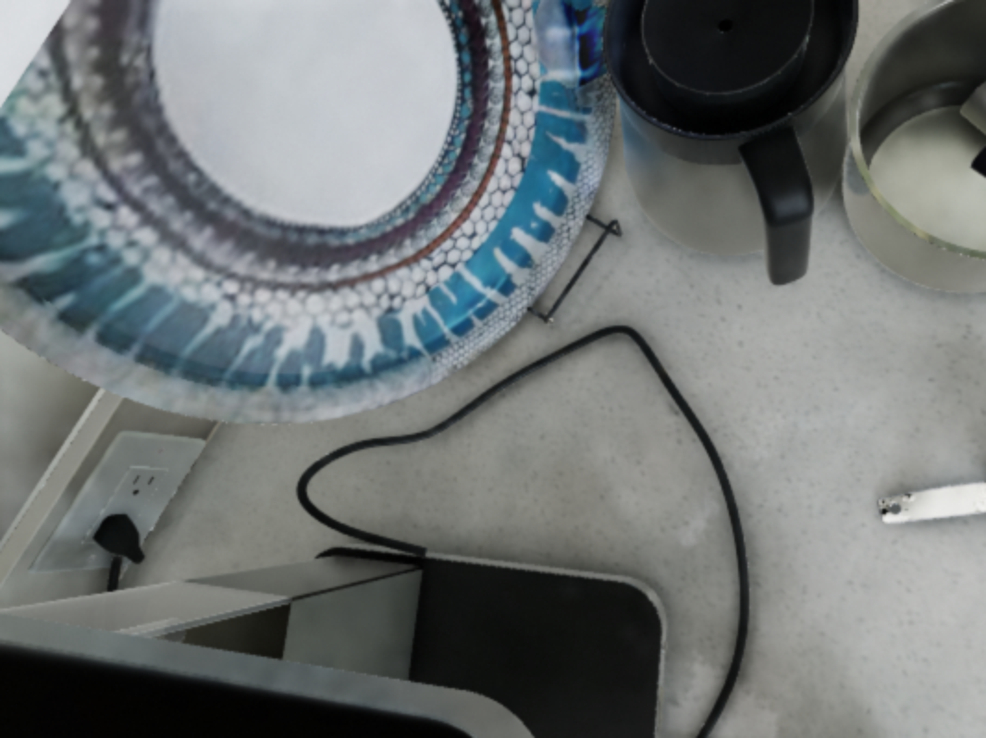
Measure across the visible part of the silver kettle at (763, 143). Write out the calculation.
True size ≈ 14.3 cm
Opposite edges: (623, 143), (846, 143)
Size in pixels = 846 − 623 = 223 px
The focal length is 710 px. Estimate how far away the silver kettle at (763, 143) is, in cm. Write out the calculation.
Depth = focal length × true size / size in pixels = 710 × 14.3 / 223 = 45.5 cm
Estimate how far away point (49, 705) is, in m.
0.21
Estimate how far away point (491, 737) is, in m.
0.20
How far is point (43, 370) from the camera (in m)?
0.47
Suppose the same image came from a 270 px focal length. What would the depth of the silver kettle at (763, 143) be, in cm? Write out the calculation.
Depth = focal length × true size / size in pixels = 270 × 14.3 / 223 = 17.3 cm
